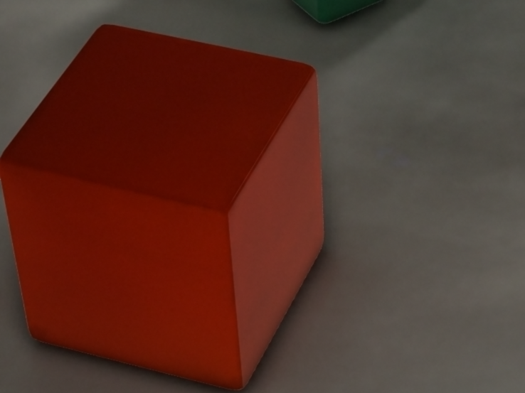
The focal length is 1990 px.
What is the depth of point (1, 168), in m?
0.391
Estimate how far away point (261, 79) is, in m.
0.406
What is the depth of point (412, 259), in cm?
44.0
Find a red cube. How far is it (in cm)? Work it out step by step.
Position in the image: (166, 155)
Endpoints: (128, 363), (194, 40)
Apparent span = √((194 − 128)² + (363 − 40)²) = 330 px
Actual span ≈ 6.9 cm
Distance = focal length × actual span / apparent span = 1990 × 6.9 / 330 = 41.6 cm
